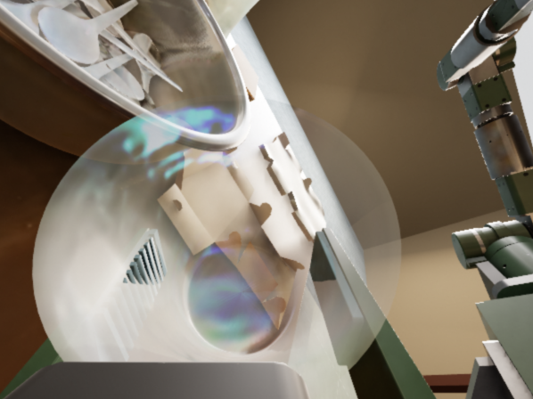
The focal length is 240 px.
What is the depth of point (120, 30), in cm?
25.7
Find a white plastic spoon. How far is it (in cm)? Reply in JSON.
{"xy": [83, 49], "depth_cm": 21.1}
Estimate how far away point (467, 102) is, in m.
0.54
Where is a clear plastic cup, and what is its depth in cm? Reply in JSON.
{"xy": [226, 229], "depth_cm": 14.7}
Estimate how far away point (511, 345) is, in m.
0.28
